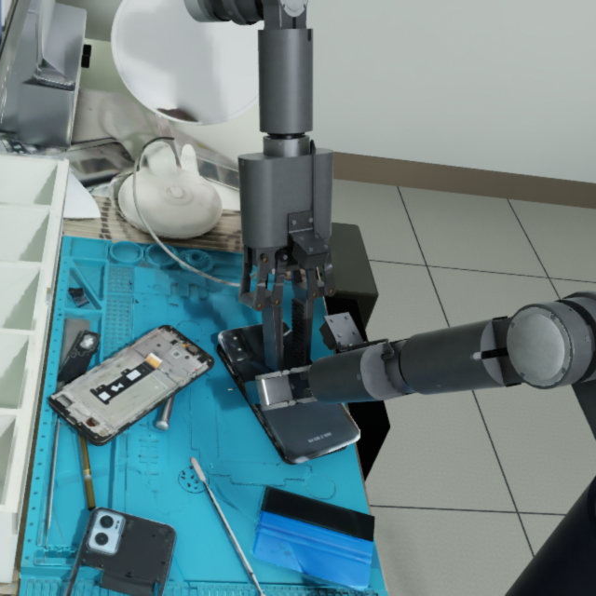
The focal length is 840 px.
If I'm looking through this camera, how far away is the blue squeegee at pixel (285, 536)?
~71.6 centimetres
depth of the slim gold rod at pixel (89, 489)
~71.4 centimetres
Not the length, the width: how wide is the blue squeegee at pixel (285, 536)?
~10.2 centimetres
